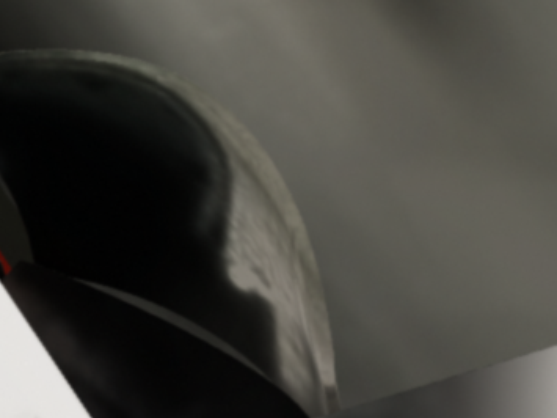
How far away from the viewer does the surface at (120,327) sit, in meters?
About 4.3m
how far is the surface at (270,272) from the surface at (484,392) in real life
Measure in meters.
About 0.3m
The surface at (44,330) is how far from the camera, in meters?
About 4.3m
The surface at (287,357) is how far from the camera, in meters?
About 4.2m
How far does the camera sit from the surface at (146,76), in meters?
About 4.1m
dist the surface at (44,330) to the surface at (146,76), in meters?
About 0.4m
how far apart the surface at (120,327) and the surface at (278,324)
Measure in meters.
About 0.2m
